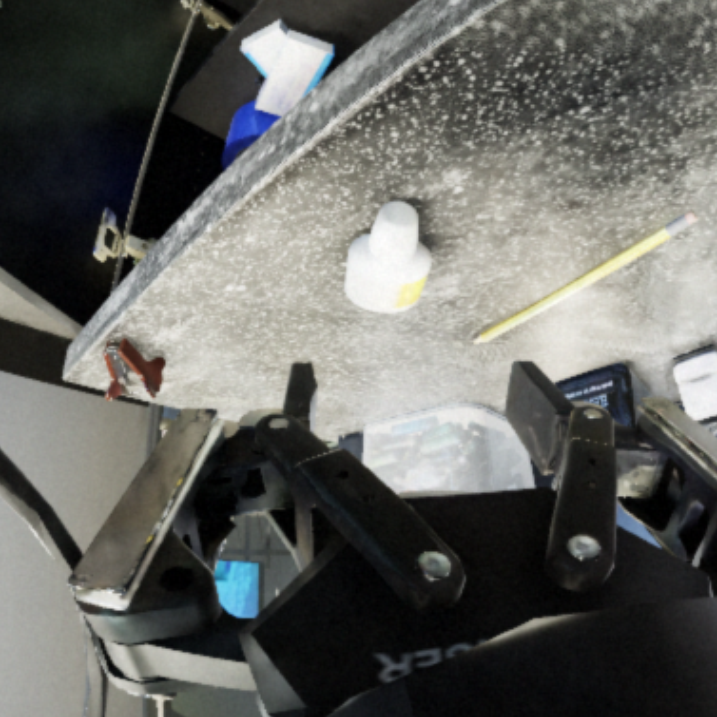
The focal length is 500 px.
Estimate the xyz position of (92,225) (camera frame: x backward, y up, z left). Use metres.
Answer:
(-0.434, 0.131, 0.262)

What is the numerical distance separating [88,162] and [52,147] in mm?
57

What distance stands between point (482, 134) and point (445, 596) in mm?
176

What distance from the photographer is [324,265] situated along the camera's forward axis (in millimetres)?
273

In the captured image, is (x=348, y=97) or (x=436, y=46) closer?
(x=436, y=46)

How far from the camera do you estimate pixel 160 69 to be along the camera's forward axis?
573 mm

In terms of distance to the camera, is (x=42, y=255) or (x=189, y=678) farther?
(x=42, y=255)

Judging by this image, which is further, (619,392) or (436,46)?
(619,392)

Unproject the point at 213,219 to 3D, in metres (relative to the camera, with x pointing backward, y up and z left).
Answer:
(-0.235, 0.069, 0.071)

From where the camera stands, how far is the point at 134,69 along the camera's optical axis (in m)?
0.51

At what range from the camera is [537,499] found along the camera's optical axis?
0.313ft

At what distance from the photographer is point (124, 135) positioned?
49.1 cm

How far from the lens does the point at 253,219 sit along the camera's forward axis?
232mm

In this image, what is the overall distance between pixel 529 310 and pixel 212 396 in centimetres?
30.9

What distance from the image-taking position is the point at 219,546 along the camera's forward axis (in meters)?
0.11

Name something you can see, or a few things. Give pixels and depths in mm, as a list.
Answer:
- white bottle (390, 288): 248 mm
- reddish-brown staple remover (151, 375): 367 mm
- yellow pencil (660, 238): 240 mm

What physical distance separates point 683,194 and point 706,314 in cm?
18.3

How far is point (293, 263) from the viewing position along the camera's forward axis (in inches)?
10.61
